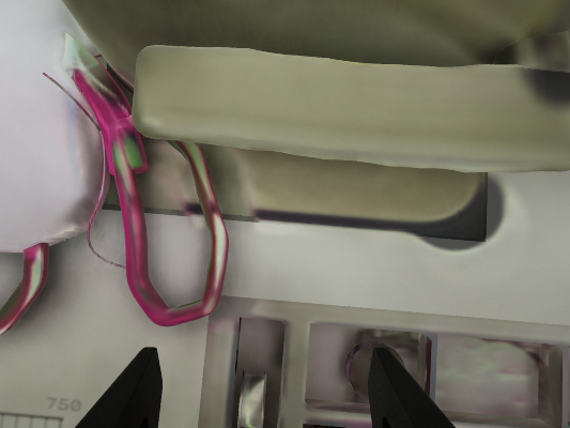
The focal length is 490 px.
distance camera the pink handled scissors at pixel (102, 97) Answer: approximately 166 mm
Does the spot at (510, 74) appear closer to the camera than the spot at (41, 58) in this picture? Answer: yes
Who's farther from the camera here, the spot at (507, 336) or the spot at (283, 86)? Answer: the spot at (507, 336)
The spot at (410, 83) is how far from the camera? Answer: approximately 112 mm
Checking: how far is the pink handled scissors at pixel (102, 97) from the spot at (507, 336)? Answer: approximately 163 mm
